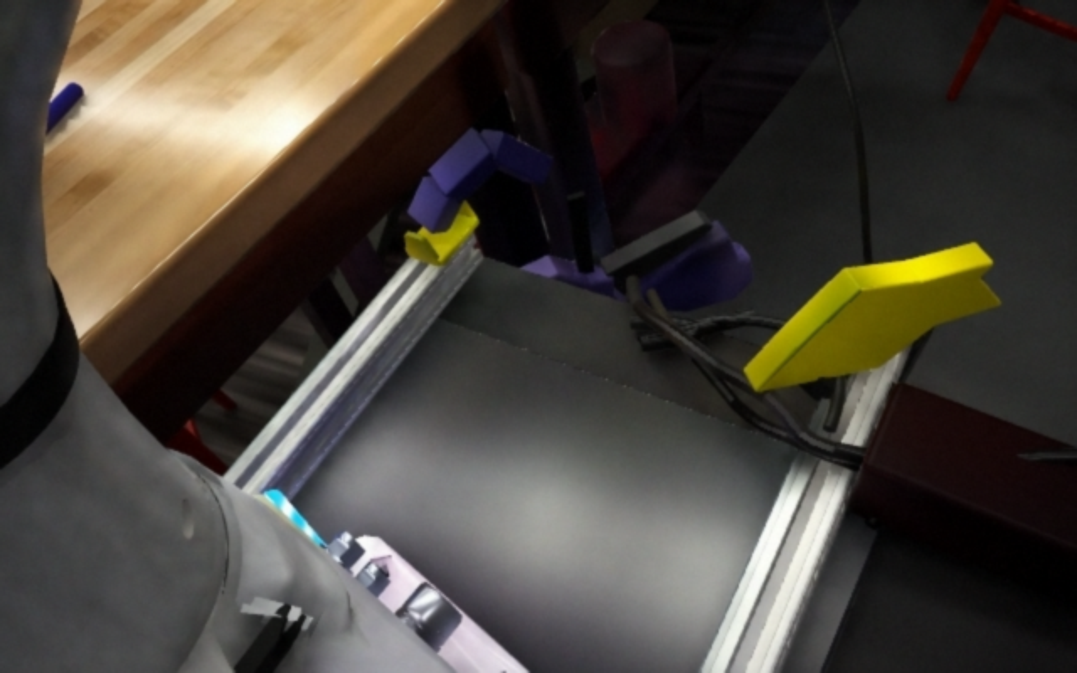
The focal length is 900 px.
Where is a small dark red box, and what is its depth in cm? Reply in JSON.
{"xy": [936, 445], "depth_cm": 36.5}
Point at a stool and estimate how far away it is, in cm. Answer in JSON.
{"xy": [975, 49], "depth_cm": 172.0}
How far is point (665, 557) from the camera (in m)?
0.409
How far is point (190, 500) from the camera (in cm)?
27.4
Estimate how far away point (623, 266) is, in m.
0.599
